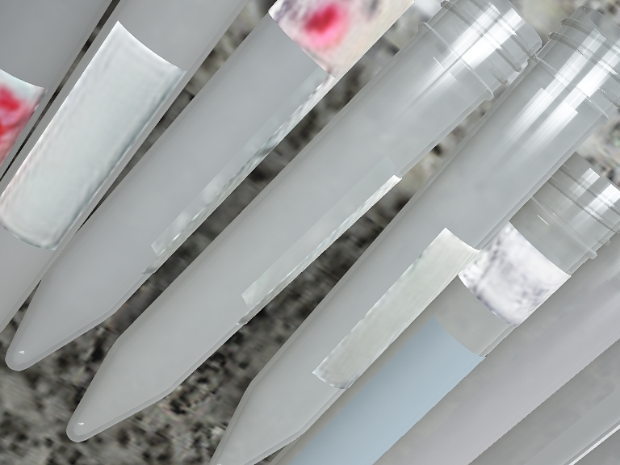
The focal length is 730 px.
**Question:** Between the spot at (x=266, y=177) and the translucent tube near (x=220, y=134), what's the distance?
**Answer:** I'd say 0.9 inches.

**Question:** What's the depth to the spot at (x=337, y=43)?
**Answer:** It's 4.5 inches away.

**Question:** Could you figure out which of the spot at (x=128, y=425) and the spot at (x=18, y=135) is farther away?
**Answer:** The spot at (x=128, y=425) is more distant.

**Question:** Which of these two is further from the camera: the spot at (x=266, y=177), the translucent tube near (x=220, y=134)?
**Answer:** The spot at (x=266, y=177).

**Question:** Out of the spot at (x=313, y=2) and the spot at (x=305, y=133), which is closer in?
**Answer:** The spot at (x=313, y=2) is in front.

